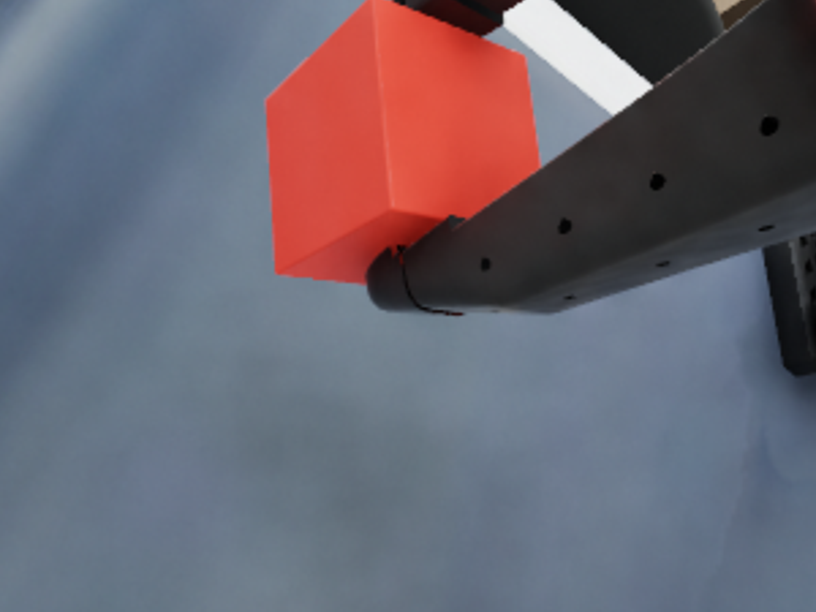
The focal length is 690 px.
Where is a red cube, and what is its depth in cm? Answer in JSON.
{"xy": [371, 183], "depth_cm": 8.8}
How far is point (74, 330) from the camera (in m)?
0.155
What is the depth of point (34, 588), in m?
0.141
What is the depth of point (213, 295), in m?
0.171
